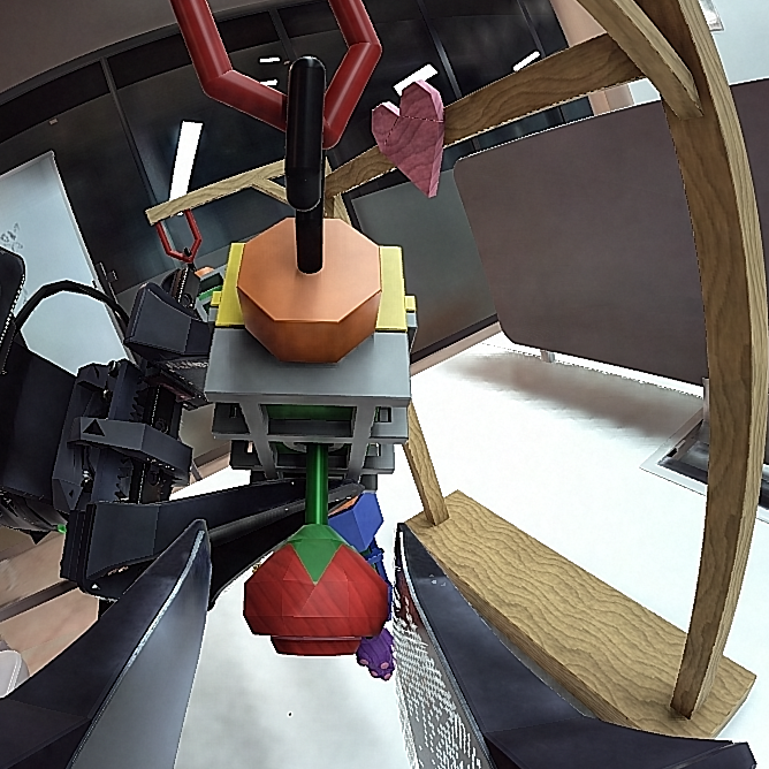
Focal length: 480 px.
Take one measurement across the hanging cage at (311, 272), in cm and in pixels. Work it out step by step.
Physical span ≈ 3.8 cm
Opposite edges: (226, 265), (403, 280)
Span in the image = sqrt((403 - 226)^2 + (280 - 265)^2) = 178 px
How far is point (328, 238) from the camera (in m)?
0.086
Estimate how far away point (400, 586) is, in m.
0.091
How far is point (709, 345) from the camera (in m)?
0.115
